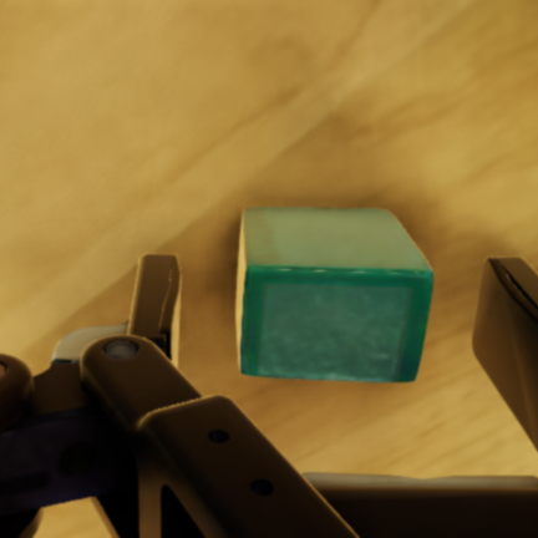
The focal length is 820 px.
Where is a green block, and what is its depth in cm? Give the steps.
Location: (294, 303)
Opposite edges: (236, 289), (431, 297)
Size in pixels = √((431 − 236)² + (297 − 289)²) = 195 px
Actual size ≈ 3.5 cm
Distance from the camera = focal length × actual size / size in pixels = 820 × 3.5 / 195 = 14.7 cm
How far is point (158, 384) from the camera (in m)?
0.111
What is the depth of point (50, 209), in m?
0.177
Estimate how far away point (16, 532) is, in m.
0.117
